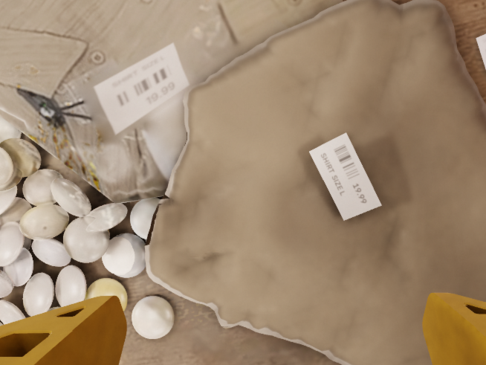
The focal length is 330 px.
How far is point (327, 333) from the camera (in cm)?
30.2
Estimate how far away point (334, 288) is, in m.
0.306
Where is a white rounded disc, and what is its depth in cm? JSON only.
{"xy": [140, 255], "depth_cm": 32.2}
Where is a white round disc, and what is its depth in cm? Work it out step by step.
Location: (86, 251)
Opposite edges: (69, 224), (102, 256)
Apparent span = √((102 - 69)² + (256 - 224)²) = 46 px
True span ≈ 4.2 cm
Distance from the camera = focal length · true span / apparent span = 330 · 4.2 / 46 = 30.1 cm
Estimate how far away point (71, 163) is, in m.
0.305
